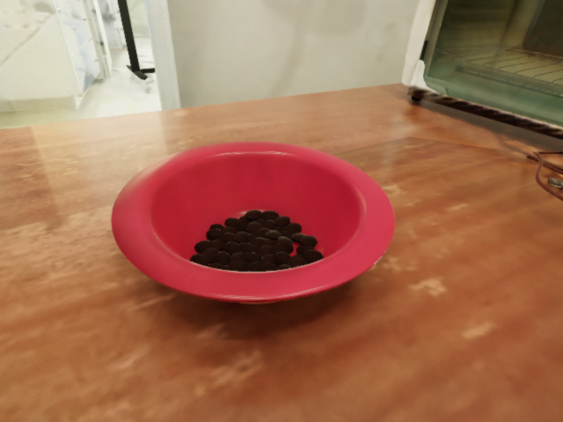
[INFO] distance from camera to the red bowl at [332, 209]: 225 mm
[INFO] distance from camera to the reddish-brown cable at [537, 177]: 281 mm
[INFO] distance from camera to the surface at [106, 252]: 218 mm
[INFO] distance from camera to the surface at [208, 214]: 237 mm
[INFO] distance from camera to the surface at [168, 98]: 1640 mm
